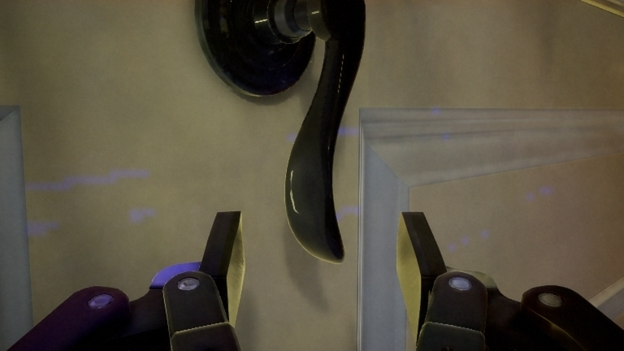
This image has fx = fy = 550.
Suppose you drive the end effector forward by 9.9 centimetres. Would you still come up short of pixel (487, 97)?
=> Yes
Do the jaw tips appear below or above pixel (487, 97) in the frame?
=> Below
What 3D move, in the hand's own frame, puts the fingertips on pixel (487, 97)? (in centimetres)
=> 12.5 centimetres right, 1.3 centimetres down, 23.8 centimetres forward
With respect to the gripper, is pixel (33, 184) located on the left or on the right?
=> Left
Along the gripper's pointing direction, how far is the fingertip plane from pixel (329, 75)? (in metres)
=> Approximately 0.056 metres
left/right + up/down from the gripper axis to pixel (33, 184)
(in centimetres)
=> 9.7 centimetres left, 1.2 centimetres up
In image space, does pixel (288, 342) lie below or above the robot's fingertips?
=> Below
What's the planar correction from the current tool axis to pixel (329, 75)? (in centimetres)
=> 0.4 centimetres right, 4.1 centimetres up
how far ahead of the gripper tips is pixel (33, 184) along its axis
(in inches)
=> Approximately 0.7 inches
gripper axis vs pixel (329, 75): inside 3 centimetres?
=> No
